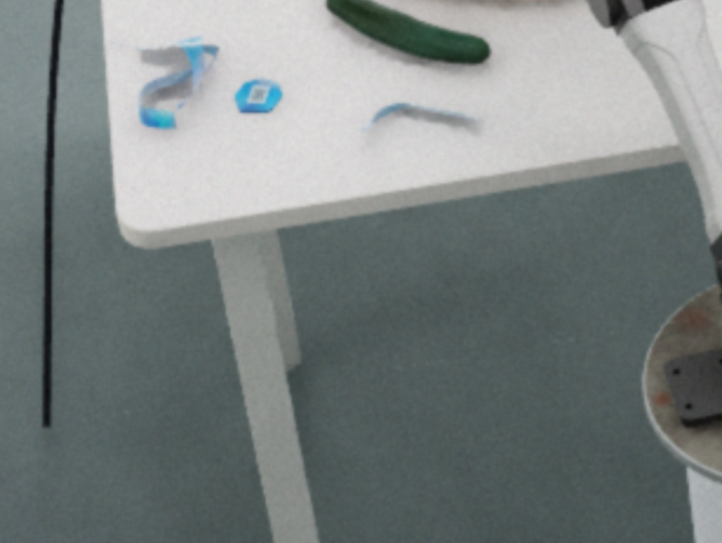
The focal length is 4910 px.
Query: Between the dark green cucumber at x=389, y=34 and the spot at pixel x=325, y=320, what's closest to the camera?
Result: dark green cucumber at x=389, y=34
Query: Less than 3 m between the lens and the curled blue strip at x=165, y=121?
Result: no
Query: Depth comparison between the spot at pixel x=570, y=27 and the spot at pixel x=530, y=384: which is farther?
Result: spot at pixel x=530, y=384
Query: Is the spot at pixel x=22, y=358 more than 3 m from where the picture was taken?
Result: yes
